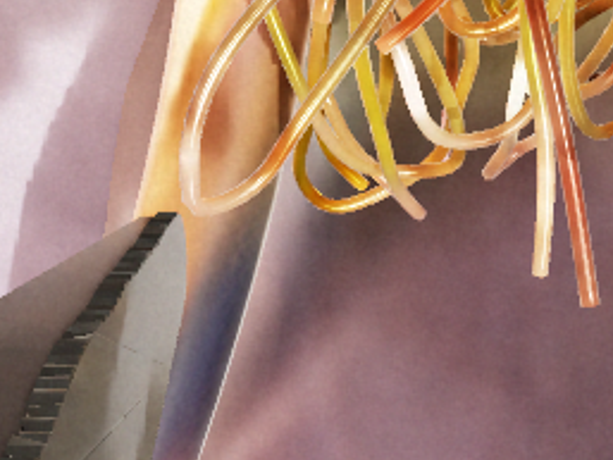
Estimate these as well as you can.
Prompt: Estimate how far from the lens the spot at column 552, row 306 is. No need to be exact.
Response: about 8 in

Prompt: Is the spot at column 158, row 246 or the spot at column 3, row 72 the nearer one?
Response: the spot at column 158, row 246

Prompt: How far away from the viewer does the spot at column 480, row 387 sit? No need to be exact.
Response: about 8 in

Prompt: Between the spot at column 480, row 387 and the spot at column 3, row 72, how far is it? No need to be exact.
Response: about 4 in

